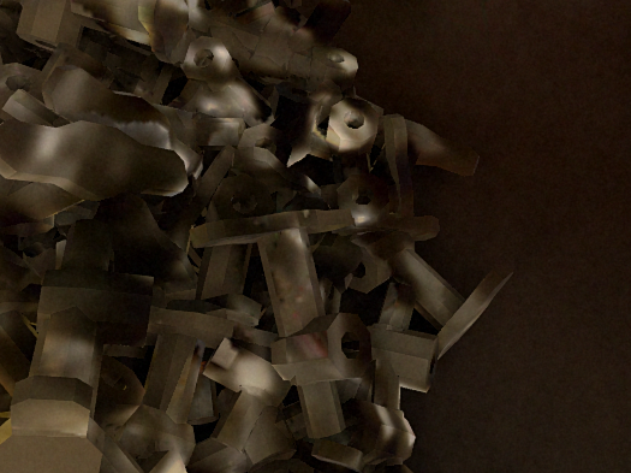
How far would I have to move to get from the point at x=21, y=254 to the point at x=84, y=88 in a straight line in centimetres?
4.2 cm
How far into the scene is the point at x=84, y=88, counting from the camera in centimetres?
13.4 cm
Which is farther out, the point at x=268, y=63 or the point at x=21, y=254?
the point at x=268, y=63
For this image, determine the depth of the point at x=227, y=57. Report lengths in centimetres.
18.2 cm
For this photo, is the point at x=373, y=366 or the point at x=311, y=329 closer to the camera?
the point at x=311, y=329
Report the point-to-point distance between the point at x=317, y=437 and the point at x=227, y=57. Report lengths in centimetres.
10.6 cm
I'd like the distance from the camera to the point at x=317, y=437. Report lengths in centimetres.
13.6 cm
